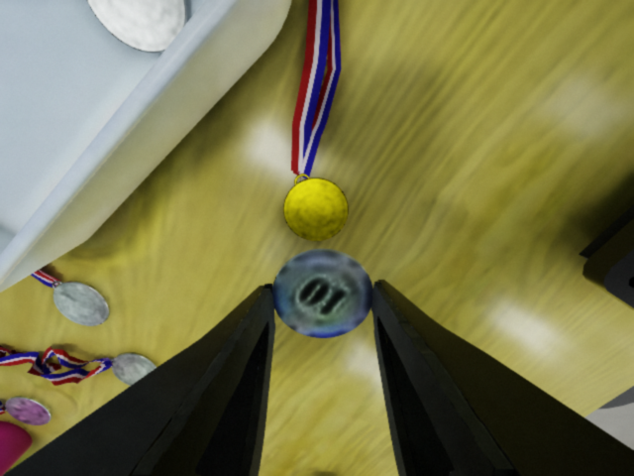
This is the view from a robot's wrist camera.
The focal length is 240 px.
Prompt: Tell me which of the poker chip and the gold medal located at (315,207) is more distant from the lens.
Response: the gold medal

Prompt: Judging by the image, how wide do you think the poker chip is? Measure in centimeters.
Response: 3.9cm

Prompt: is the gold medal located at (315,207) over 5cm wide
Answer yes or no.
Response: no

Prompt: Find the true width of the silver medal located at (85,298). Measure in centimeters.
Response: 3.8cm

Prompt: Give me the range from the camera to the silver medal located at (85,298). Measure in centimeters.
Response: 16.3cm

